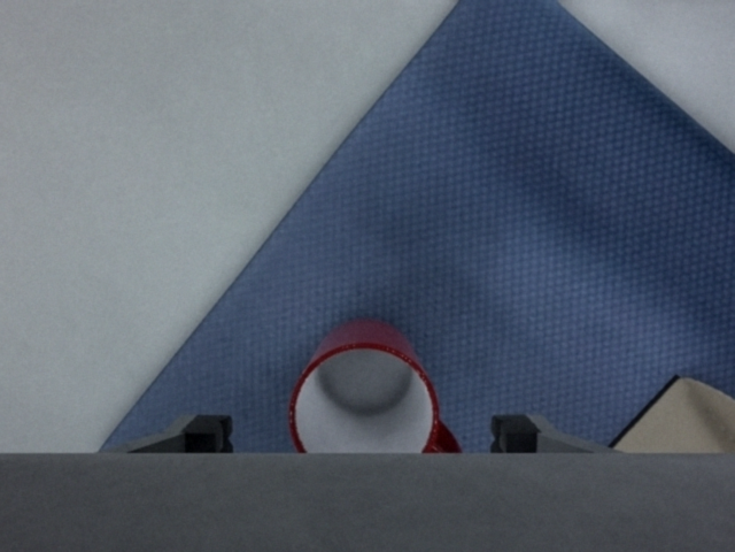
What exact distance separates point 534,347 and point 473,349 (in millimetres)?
39

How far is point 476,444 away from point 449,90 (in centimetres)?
22.5

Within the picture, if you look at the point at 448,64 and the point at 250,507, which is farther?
the point at 448,64

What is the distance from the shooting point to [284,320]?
12.91 inches

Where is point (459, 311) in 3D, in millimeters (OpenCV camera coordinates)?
(59, 22, 327)

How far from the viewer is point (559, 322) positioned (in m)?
0.33

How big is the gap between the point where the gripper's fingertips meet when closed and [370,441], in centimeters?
13.5

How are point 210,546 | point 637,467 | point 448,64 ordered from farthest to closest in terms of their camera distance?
point 448,64, point 637,467, point 210,546

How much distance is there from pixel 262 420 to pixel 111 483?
249 millimetres

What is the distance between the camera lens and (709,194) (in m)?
0.32

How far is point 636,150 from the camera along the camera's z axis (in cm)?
31.9

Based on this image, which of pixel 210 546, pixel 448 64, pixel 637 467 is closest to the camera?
pixel 210 546

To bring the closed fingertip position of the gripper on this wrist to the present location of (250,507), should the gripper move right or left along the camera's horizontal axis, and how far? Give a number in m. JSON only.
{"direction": "left", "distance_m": 0.017}

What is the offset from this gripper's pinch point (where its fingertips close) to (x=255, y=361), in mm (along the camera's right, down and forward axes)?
(-70, 5, 172)

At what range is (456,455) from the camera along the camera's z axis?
0.342ft

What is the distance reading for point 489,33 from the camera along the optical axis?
1.029 ft

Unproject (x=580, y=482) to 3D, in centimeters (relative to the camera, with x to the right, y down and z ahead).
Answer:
(3.8, 3.7, 9.2)

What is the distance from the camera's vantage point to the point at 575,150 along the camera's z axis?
31.9 cm

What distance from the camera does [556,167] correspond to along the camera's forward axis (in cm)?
32.0

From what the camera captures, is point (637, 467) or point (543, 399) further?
point (543, 399)

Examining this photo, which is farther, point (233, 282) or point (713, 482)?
point (233, 282)

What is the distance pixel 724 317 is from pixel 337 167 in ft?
0.87

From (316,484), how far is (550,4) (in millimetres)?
323

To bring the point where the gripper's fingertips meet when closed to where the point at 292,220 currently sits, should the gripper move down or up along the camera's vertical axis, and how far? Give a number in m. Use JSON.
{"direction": "up", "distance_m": 0.085}

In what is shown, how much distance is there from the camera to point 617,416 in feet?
1.09

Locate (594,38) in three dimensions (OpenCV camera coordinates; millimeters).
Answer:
(139, -145, 315)

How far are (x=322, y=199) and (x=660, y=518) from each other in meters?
0.27
